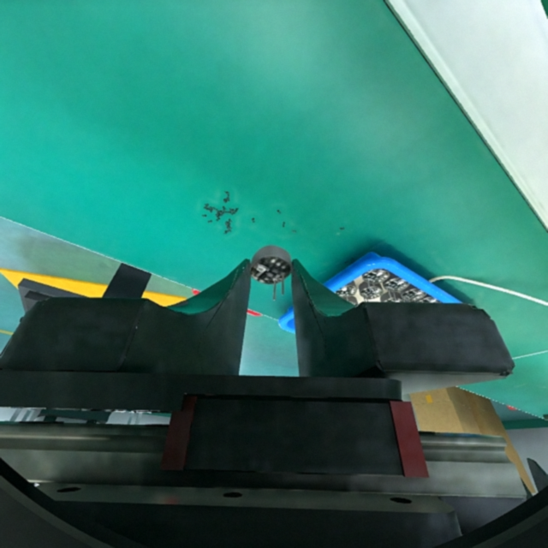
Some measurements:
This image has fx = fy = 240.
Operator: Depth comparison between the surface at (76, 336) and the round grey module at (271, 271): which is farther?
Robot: round grey module at (271, 271)
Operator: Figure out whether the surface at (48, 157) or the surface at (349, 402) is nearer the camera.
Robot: surface at (349, 402)
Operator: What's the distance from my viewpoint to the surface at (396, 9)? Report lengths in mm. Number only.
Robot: 117
